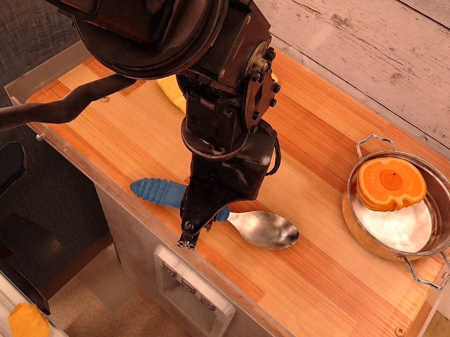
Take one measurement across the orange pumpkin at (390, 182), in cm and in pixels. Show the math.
Physical size ≈ 4.8 cm
Edges: (390, 157), (392, 211)
Size in pixels = sqrt((392 - 390)^2 + (211 - 157)^2) = 54 px
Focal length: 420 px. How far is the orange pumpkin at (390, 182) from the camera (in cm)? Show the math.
Distance = focal length * physical size / size in pixels = 420 * 4.8 / 54 = 37.3 cm
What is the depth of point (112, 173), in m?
0.372
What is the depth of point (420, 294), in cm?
34.4
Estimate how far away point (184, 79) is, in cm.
22.1
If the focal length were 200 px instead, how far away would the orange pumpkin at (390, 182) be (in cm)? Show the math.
Distance = focal length * physical size / size in pixels = 200 * 4.8 / 54 = 17.8 cm
